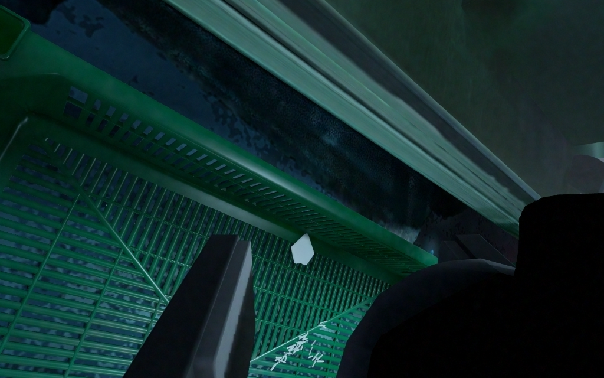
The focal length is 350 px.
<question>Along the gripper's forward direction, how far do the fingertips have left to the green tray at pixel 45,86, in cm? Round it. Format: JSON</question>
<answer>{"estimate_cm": 10}</answer>
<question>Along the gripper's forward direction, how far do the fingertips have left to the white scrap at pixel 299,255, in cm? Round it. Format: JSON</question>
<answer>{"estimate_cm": 19}</answer>
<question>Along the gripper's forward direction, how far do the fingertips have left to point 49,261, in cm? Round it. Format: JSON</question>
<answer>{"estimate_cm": 10}</answer>
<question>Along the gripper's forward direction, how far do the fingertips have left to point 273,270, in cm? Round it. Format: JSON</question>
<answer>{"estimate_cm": 18}</answer>
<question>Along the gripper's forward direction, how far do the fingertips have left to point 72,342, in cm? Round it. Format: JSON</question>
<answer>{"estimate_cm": 9}</answer>
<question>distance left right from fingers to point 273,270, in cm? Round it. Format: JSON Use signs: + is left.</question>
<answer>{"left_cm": 3}</answer>
